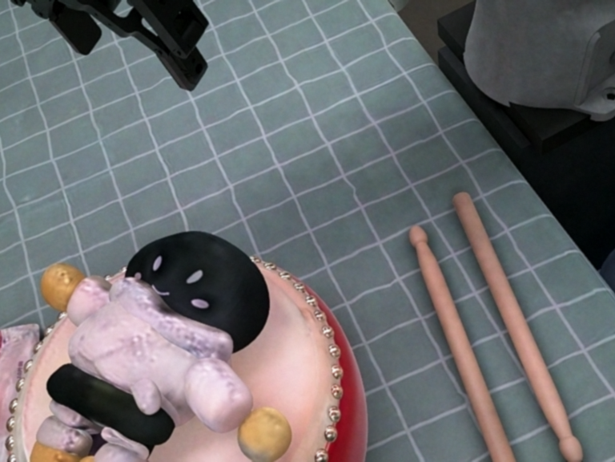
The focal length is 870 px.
(1) What depth would a depth sensor at the camera report for the wooden drumstick located at 566,442? Round it. Say it as you would aloud.
Solution: sixty centimetres
(2) What depth would a depth sensor at the camera report for the spot at 203,217? Round it. Say it as you would aloud.
Solution: seventy-seven centimetres
(3) What depth would a depth sensor at the camera report for the spot at 362,94? Round it. Say it as you would aloud.
Solution: eighty-two centimetres
(4) What depth would a depth sensor at the camera report for the spot at 130,120? Round it. Say it as you would aloud.
Solution: eighty-five centimetres
(5) What depth would a depth sensor at the camera report for the spot at 291,132? Round it. Say it as you would aloud.
Solution: eighty-one centimetres
(6) What depth would a depth sensor at the camera report for the spot at 106,66? Round it. Say it as you would aloud.
Solution: eighty-nine centimetres
(7) Give me the depth of the spot at 270,57. Round it. Say it as you would aloud.
Solution: eighty-six centimetres
